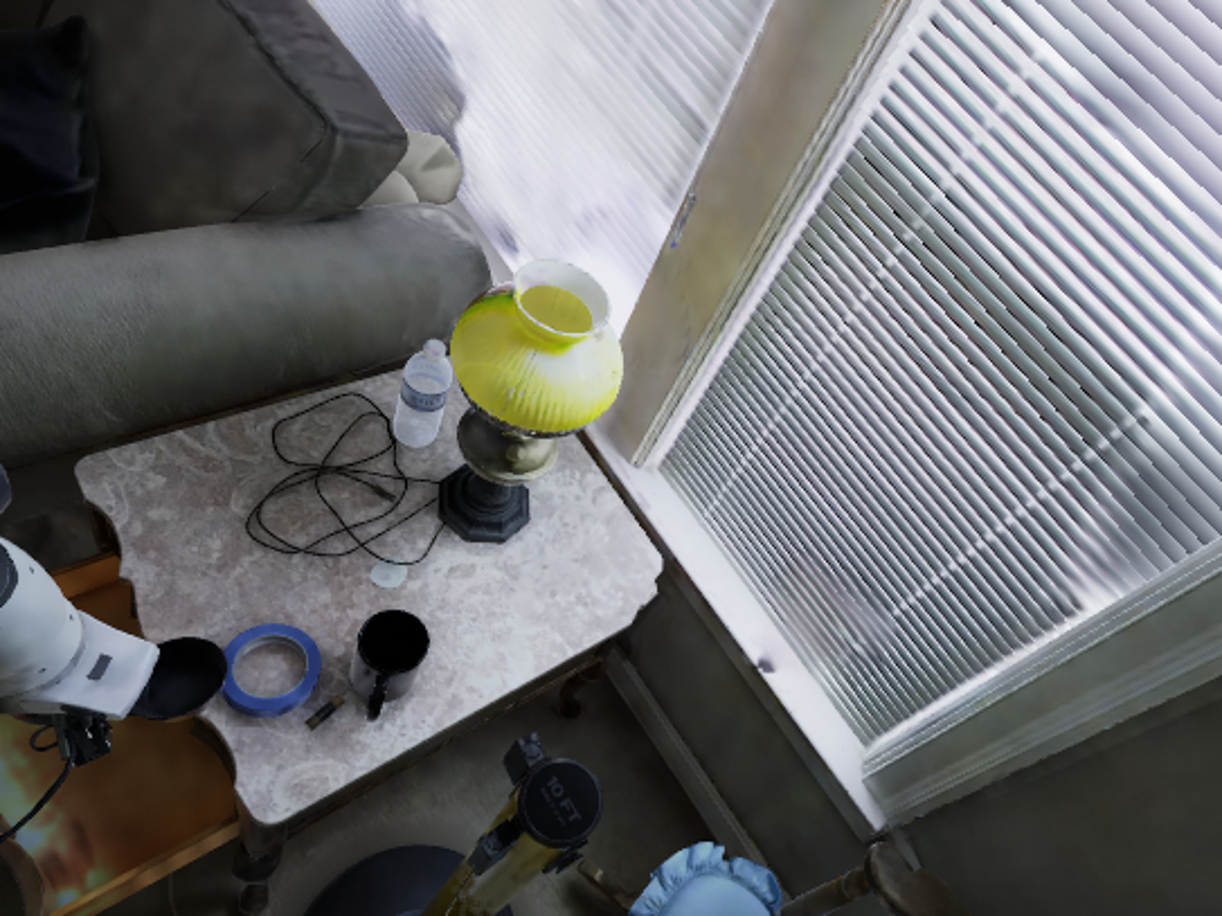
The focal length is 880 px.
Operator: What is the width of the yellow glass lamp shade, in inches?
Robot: 7.4 inches
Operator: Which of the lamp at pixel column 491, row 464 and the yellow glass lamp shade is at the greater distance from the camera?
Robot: The lamp
